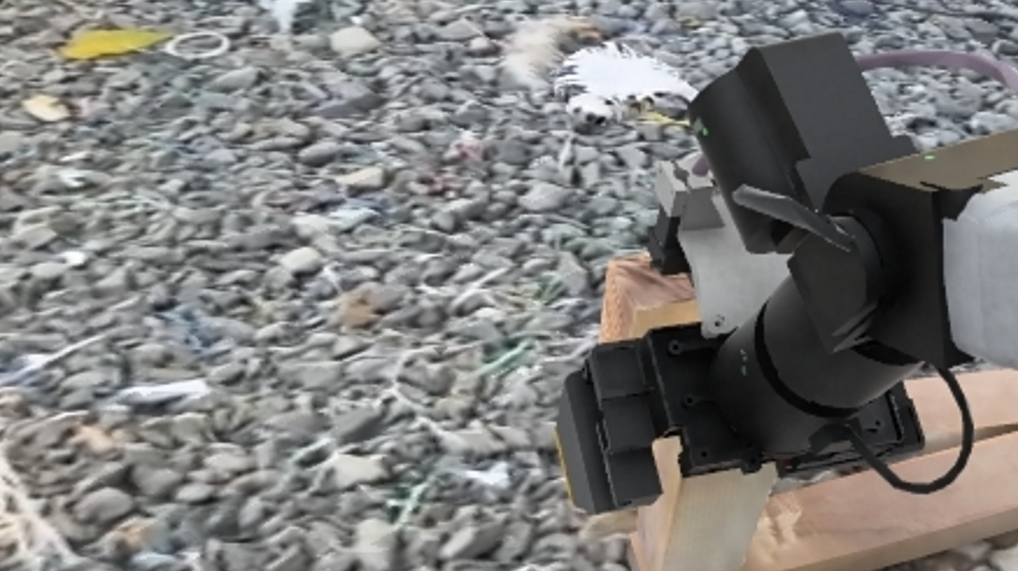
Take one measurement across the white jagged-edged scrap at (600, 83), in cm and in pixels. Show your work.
Real span ≈ 9.4 cm
Endpoints: (554, 93), (675, 69)
Apparent span = √((675 − 554)² + (93 − 69)²) = 123 px
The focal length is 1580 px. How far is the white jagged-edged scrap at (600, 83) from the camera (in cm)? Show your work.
Depth = focal length × real span ÷ apparent span = 1580 × 9.4 ÷ 123 = 120.7 cm
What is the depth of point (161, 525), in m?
0.774
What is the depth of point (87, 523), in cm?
77.7
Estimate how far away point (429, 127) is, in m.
1.116
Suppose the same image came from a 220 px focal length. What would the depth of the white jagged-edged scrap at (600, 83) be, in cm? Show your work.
Depth = focal length × real span ÷ apparent span = 220 × 9.4 ÷ 123 = 16.8 cm
